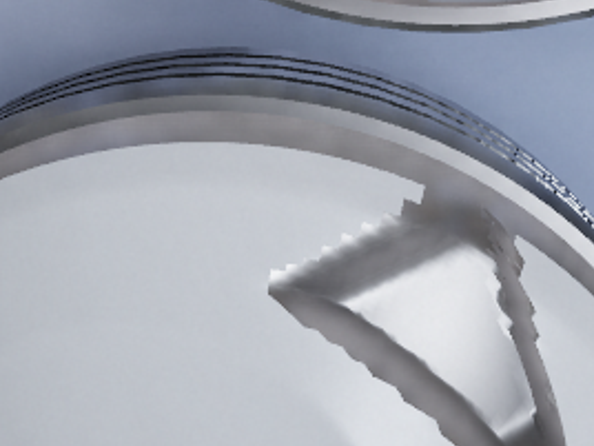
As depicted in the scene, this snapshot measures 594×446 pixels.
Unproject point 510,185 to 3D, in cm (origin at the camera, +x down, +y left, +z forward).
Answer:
(-0.3, -1.6, 9.7)

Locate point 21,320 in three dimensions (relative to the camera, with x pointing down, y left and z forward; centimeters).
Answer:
(0.6, 1.8, 8.8)

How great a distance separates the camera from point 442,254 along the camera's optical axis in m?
0.092

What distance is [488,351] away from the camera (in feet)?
0.302

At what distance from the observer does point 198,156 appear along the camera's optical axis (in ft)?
0.294

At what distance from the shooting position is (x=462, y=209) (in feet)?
0.303

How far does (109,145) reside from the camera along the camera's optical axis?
9.2 centimetres

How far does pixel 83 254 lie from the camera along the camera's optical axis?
88mm

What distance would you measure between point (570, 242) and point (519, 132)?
30mm

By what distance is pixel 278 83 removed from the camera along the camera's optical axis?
9.8cm

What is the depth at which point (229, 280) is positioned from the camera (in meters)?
0.087

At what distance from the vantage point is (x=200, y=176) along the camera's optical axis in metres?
0.089

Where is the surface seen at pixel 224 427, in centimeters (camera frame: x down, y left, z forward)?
(1.3, 0.5, 8.7)
